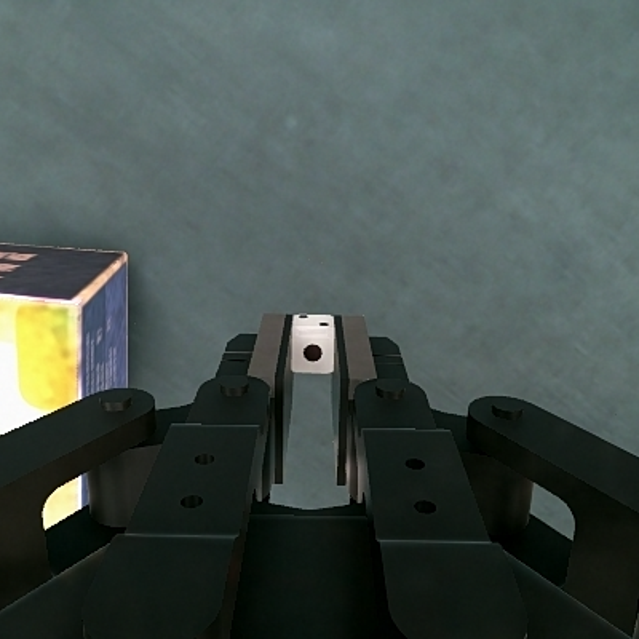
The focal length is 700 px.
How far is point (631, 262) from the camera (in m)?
0.242
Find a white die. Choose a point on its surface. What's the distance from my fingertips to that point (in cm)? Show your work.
Where the fingertips would meet: pixel (313, 366), depth ≈ 15.6 cm
White die: pixel (310, 344), depth ≈ 15.2 cm
Forward = object depth - fingertip depth = 15.2 - 15.6 = -0.4 cm
Right of the fingertips ≈ -0.1 cm
Down from the fingertips ≈ -0.5 cm
Total distance = sqrt(forward^2 + right^2 + down^2) = sqrt((-0.4)^2 + (-0.1)^2 + (-0.5)^2) = 0.6 cm
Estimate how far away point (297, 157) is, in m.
0.231
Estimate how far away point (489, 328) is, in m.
0.251
